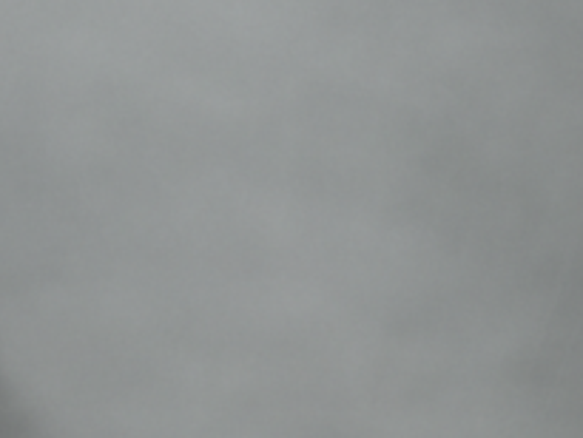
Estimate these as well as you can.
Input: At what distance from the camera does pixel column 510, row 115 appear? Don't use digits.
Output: Seventeen centimetres
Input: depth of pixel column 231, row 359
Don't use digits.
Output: Eighteen centimetres
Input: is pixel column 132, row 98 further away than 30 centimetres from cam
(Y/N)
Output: N
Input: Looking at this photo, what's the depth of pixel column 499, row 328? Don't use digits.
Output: Eighteen centimetres
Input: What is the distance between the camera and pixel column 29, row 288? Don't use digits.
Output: Seventeen centimetres
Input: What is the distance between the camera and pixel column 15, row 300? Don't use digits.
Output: Seventeen centimetres
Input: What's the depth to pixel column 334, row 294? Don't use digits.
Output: Seventeen centimetres
